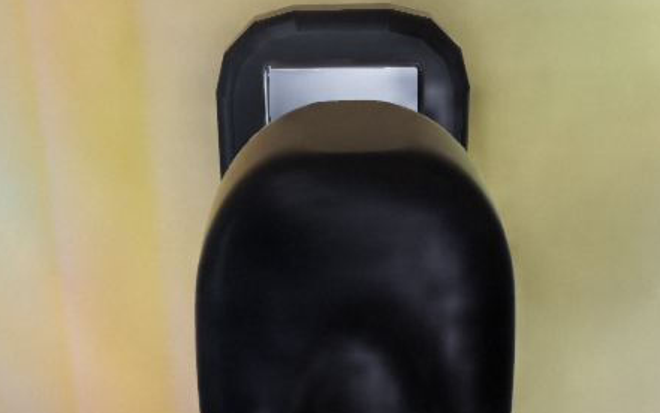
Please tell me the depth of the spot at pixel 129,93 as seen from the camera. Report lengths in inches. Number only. 6.1
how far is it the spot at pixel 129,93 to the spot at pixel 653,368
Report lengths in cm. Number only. 8.3
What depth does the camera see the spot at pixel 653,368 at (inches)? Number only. 6.7
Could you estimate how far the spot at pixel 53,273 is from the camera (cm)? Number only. 16.5
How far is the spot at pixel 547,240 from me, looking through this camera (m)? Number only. 0.164
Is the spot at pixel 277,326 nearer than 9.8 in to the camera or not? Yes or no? yes
